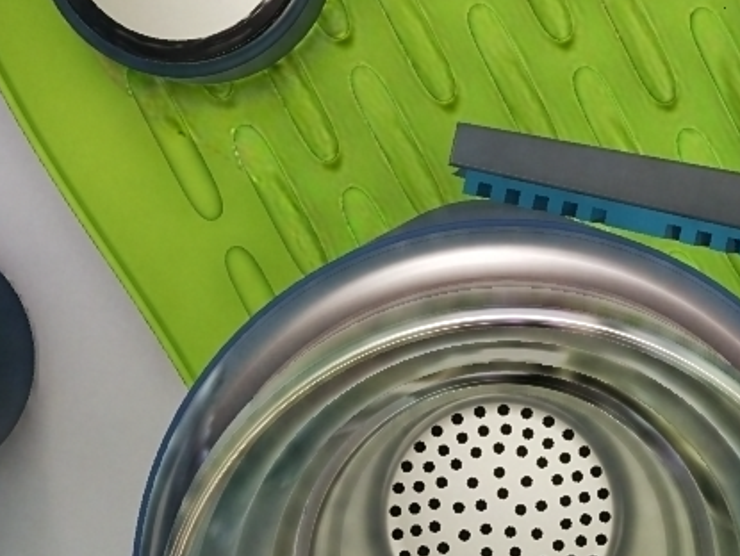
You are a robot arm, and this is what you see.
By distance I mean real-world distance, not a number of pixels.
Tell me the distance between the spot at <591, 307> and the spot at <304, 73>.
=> 10.4 in
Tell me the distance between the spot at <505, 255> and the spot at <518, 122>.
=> 9.6 in
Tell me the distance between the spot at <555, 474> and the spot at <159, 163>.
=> 9.1 in
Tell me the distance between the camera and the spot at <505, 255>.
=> 4.9 in
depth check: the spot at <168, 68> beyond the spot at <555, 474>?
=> yes
